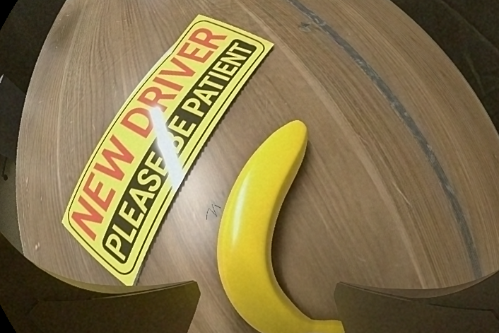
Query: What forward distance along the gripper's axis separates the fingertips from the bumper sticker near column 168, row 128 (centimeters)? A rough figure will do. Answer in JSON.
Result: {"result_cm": 9}
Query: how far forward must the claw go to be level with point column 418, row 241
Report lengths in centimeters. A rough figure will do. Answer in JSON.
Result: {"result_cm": 5}
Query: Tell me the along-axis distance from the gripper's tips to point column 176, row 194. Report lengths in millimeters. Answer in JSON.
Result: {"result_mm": 64}
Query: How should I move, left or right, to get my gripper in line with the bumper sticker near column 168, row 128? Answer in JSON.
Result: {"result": "left"}
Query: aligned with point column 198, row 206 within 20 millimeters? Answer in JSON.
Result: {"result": false}
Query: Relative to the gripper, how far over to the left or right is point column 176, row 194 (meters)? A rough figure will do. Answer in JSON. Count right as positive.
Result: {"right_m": -0.07}
